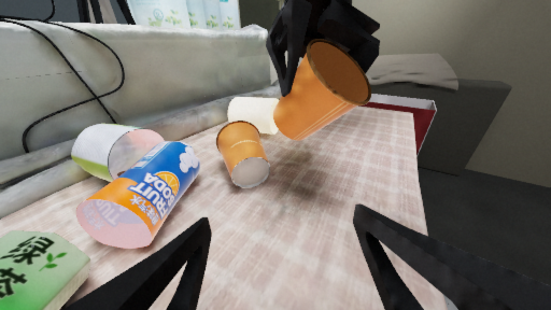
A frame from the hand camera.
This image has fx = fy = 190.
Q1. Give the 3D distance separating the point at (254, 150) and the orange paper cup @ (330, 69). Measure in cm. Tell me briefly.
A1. approx 13.0 centimetres

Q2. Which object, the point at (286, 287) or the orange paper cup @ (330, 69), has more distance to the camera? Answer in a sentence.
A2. The orange paper cup @ (330, 69) is more distant.

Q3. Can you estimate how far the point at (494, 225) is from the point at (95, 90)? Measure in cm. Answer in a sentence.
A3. I'd say 144.5 centimetres.

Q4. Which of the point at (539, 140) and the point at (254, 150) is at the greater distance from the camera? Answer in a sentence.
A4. The more distant is the point at (539, 140).

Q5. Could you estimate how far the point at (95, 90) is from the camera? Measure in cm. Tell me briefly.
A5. Maybe 29.4 centimetres.

